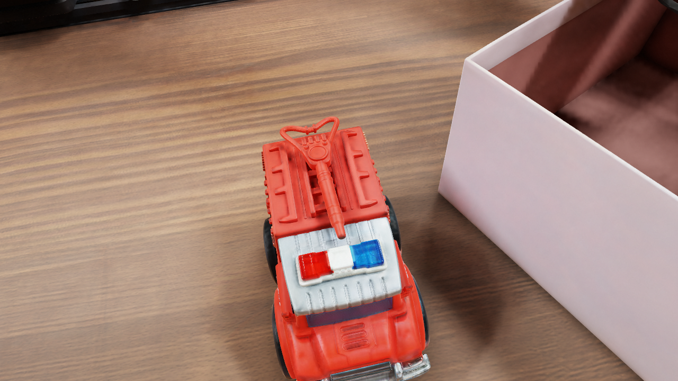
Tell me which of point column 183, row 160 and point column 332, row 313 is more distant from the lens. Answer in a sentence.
Point column 183, row 160 is farther.
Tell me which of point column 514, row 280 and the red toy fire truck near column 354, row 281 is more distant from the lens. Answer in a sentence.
Point column 514, row 280 is farther.
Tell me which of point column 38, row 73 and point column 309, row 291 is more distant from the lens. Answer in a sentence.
Point column 38, row 73 is farther.
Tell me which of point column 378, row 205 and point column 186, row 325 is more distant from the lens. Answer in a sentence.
Point column 186, row 325 is farther.
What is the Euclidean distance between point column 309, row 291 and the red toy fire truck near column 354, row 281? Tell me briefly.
Roughly 16 mm in a straight line.
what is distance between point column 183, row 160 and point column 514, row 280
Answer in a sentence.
I'd say 203 mm.
